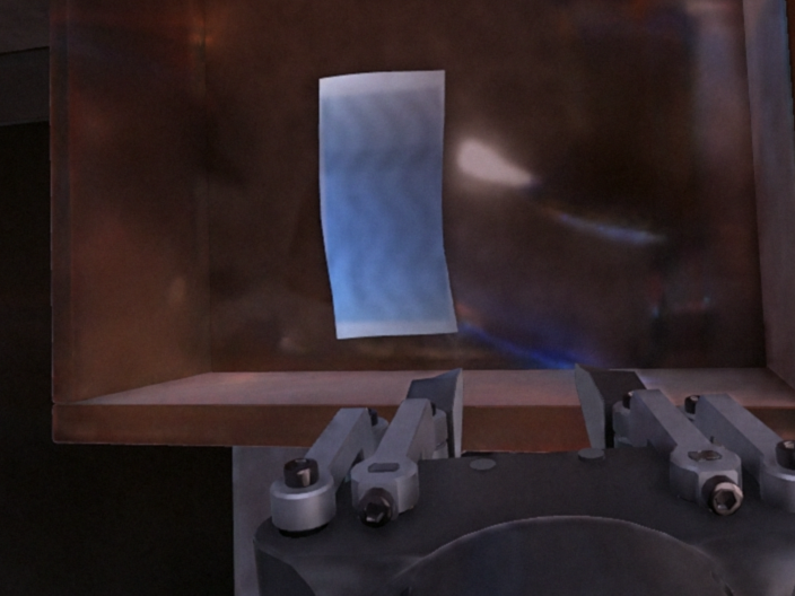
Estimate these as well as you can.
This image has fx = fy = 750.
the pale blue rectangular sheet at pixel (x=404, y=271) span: 14.6 cm
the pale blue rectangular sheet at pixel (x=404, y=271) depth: 41.0 cm
